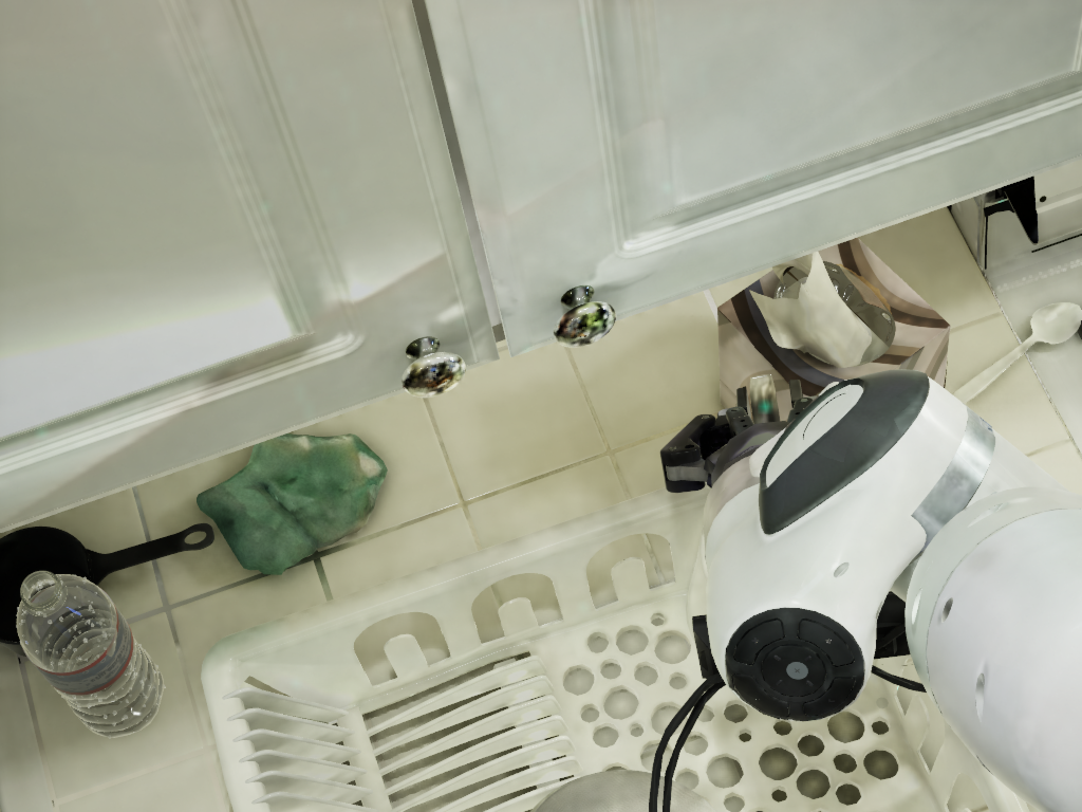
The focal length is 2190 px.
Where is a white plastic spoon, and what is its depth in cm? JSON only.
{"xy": [1050, 320], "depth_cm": 158.1}
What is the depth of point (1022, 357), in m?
1.560
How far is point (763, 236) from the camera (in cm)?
105.1
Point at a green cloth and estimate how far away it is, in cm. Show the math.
Location: (311, 513)
Endpoints: (228, 545), (366, 444)
Size in the image = sqrt((366 - 228)**2 + (545 - 444)**2) = 171 px
Real size ~ 12.2 cm
Distance from the camera = focal length * real size / size in the image = 2190 * 12.2 / 171 = 156.2 cm
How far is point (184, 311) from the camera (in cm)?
94.7
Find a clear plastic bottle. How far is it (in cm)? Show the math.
Location: (78, 631)
Endpoints: (47, 680), (126, 621)
Size in the image = sqrt((126 - 47)**2 + (680 - 621)**2) = 99 px
Real size ~ 6.2 cm
Distance from the camera = focal length * real size / size in the image = 2190 * 6.2 / 99 = 137.2 cm
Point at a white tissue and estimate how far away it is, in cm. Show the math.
Location: (808, 321)
Endpoints: (774, 341), (841, 299)
Size in the image = sqrt((841 - 774)**2 + (341 - 299)**2) = 79 px
Real size ~ 5.0 cm
Distance from the camera = focal length * real size / size in the image = 2190 * 5.0 / 79 = 138.6 cm
